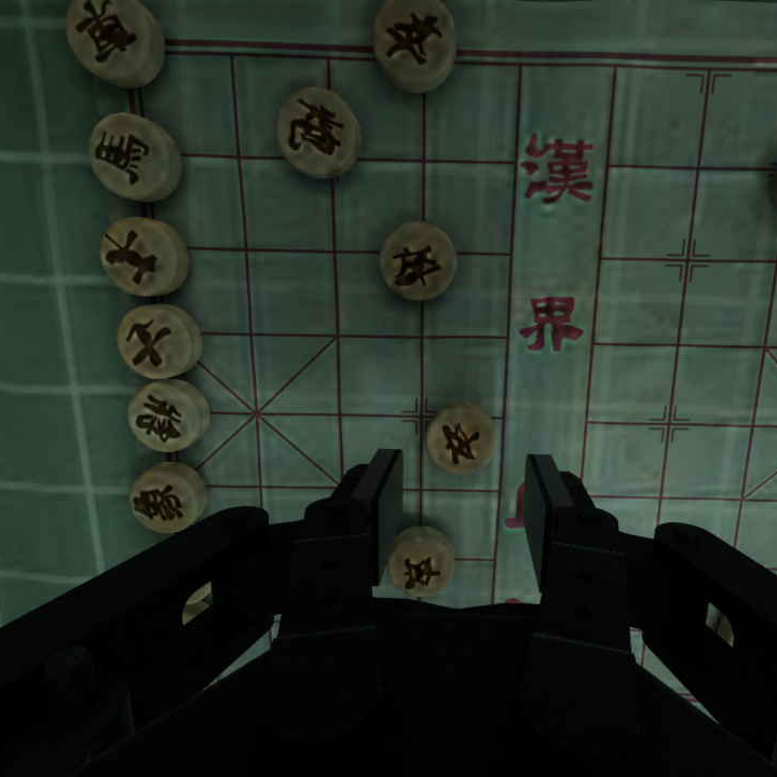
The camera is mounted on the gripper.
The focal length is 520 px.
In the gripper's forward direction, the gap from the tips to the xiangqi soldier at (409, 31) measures 32 mm.
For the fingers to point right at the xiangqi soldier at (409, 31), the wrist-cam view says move up.
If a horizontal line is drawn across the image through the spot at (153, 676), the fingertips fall above it.
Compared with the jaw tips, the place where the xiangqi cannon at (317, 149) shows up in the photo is higher.
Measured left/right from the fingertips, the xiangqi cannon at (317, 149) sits 45 mm to the left.
